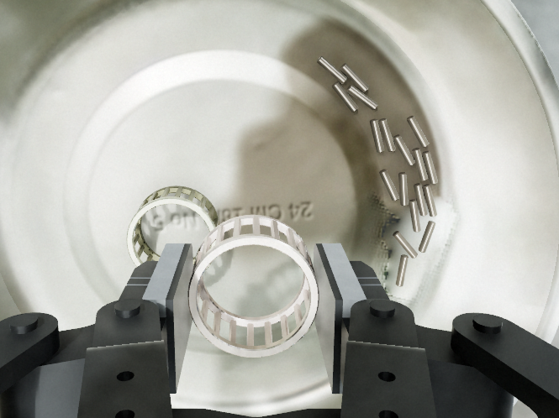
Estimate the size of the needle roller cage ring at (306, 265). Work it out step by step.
Physical span ≈ 3.7 cm
Edges: (253, 215), (253, 357)
Apparent span = 357 − 215 = 142 px
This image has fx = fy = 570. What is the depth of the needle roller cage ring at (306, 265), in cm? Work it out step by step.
Depth = focal length × physical span ÷ apparent span = 570 × 3.7 ÷ 142 = 14.9 cm
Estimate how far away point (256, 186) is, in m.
0.224
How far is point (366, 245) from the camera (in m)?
0.232
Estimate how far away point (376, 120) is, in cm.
22.0
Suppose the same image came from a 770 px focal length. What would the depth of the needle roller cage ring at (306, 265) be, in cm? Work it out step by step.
Depth = focal length × physical span ÷ apparent span = 770 × 3.7 ÷ 142 = 20.1 cm
